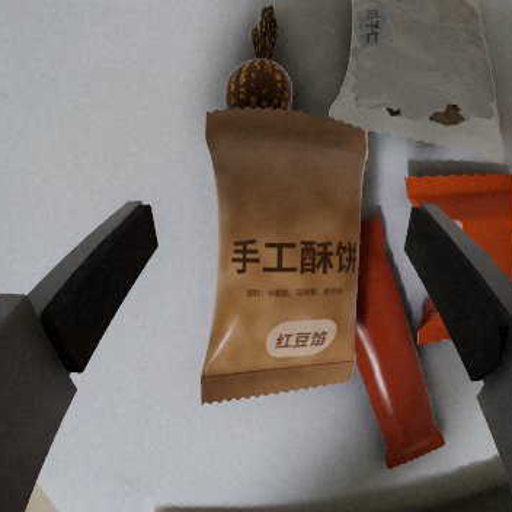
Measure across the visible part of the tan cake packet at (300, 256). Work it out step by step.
Physical span ≈ 3.7 cm
Edge pixels: (216, 255), (359, 258)
Apparent span = √((359 − 216)² + (258 − 255)²) = 143 px
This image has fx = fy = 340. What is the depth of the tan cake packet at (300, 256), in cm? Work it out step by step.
Depth = focal length × physical span / apparent span = 340 × 3.7 / 143 = 8.8 cm
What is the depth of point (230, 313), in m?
0.080
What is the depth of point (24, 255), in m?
0.130
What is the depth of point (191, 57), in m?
0.117
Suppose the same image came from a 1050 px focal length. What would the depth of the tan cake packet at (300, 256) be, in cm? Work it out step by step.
Depth = focal length × physical span / apparent span = 1050 × 3.7 / 143 = 27.2 cm
